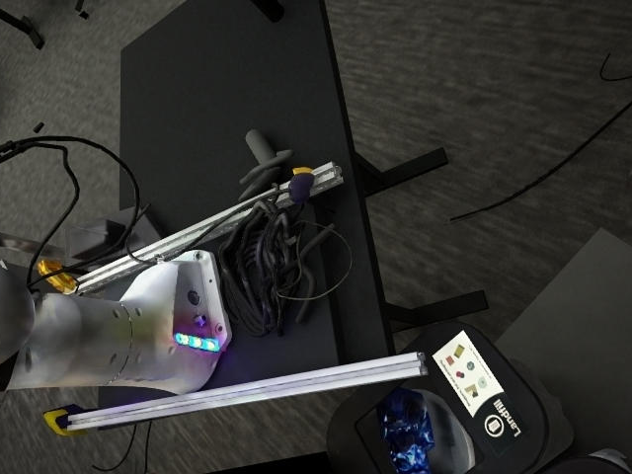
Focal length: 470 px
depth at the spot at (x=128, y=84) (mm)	1094
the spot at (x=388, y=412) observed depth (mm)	1011
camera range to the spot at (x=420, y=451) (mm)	944
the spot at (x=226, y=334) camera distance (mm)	694
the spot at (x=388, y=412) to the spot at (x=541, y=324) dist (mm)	578
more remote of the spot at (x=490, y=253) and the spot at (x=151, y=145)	spot at (x=490, y=253)
